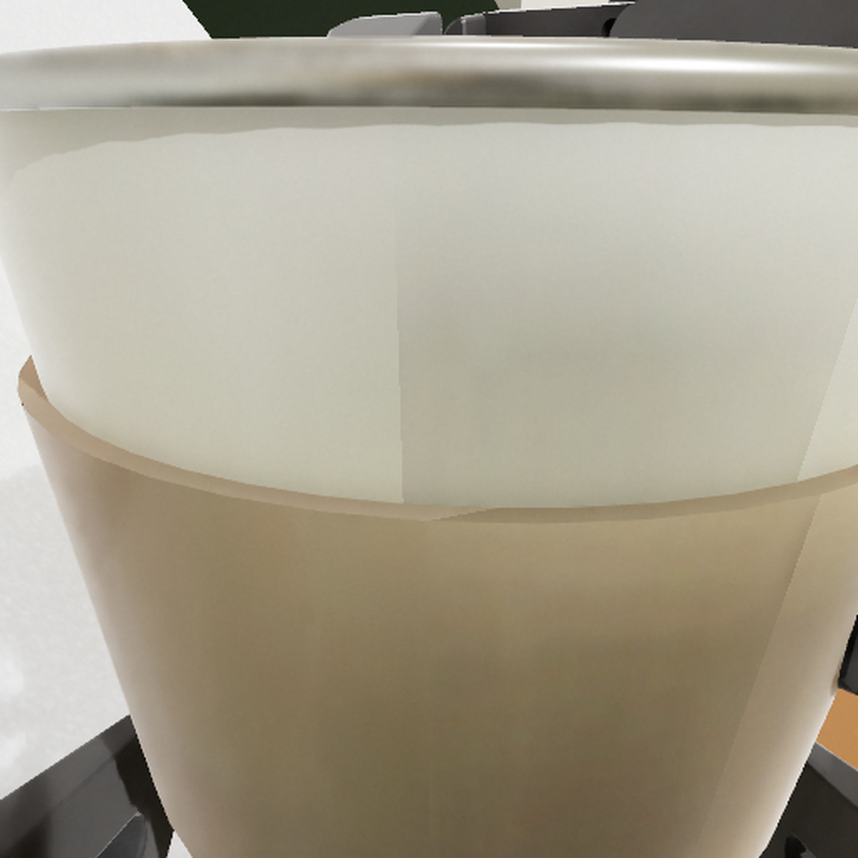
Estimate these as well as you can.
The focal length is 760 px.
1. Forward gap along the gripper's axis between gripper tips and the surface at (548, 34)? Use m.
It's 0.07 m.
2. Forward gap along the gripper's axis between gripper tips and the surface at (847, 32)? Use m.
It's 0.03 m.
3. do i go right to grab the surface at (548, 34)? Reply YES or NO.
YES
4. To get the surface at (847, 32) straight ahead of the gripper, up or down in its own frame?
Move up.
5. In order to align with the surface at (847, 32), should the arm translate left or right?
It's right for the surface at (847, 32).
